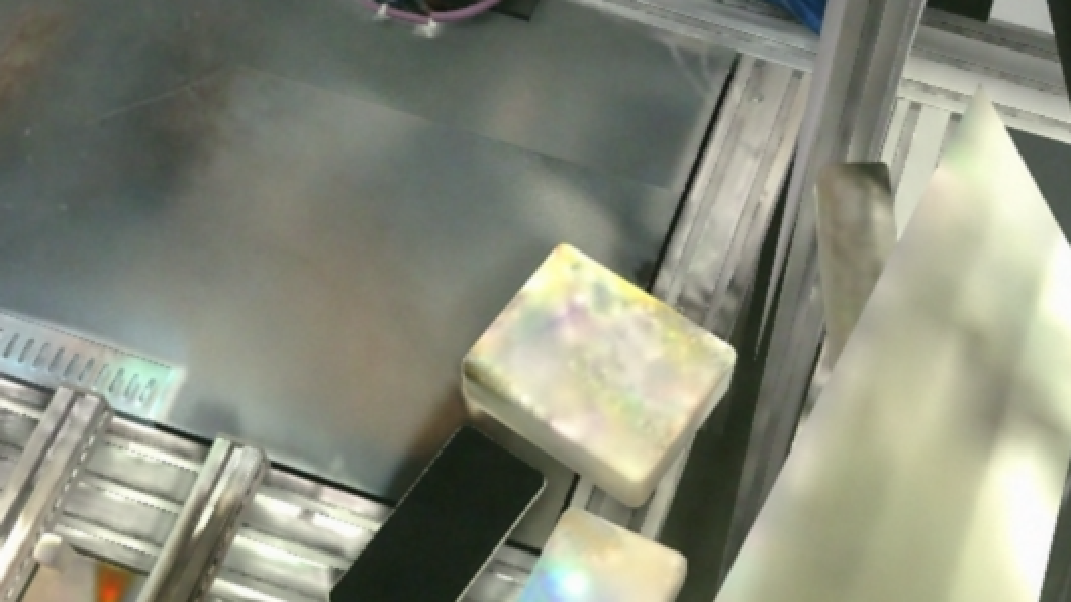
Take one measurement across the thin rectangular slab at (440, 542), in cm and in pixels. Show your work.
Actual span ~ 6.9 cm
Edges: (395, 509), (481, 573)
Span in the image = sqrt((481 - 395)**2 + (573 - 509)**2) = 107 px
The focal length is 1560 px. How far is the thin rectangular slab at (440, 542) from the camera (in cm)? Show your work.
Distance from the camera = focal length * actual span / span in the image = 1560 * 6.9 / 107 = 100.6 cm
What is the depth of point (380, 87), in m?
1.140
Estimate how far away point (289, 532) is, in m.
0.990
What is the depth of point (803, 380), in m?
1.091
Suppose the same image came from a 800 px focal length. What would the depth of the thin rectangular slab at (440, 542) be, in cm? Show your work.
Distance from the camera = focal length * actual span / span in the image = 800 * 6.9 / 107 = 51.6 cm
